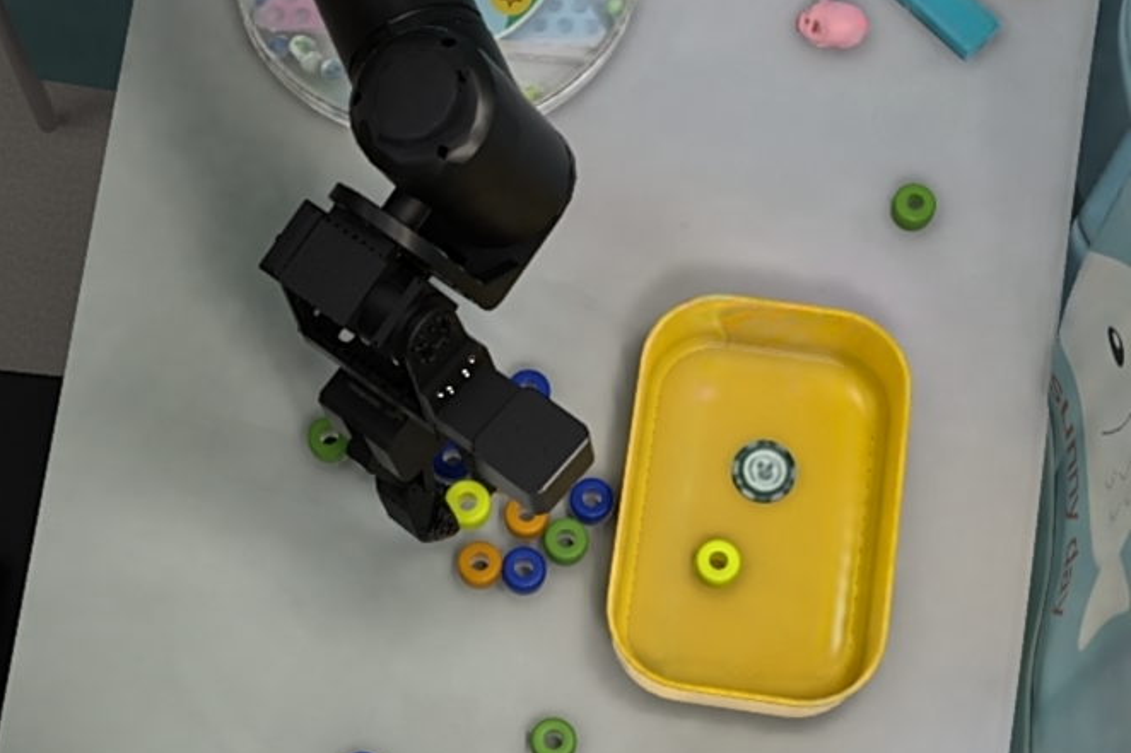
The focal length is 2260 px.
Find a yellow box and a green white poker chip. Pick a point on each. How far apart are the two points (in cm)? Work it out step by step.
Yellow box: at (826, 555), depth ~ 139.2 cm
Green white poker chip: at (757, 472), depth ~ 140.6 cm
Difference across the image ~ 6.5 cm
Depth difference = 140.6 - 139.2 = 1.4 cm
Total distance = sqrt(difference across the image**2 + depth difference**2) = sqrt(6.5**2 + 1.4**2) = 6.6 cm
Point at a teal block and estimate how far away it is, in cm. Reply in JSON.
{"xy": [949, 7], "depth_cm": 149.7}
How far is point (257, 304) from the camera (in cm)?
145.3
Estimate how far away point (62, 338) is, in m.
2.24
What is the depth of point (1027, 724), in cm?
138.1
